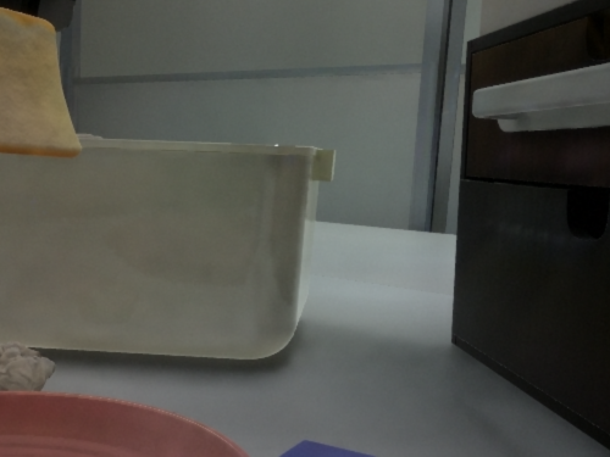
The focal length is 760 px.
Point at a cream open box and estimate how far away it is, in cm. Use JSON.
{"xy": [121, 272], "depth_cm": 43.9}
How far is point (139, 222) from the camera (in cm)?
43.5
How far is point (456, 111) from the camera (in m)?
1.385
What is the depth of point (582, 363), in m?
0.356
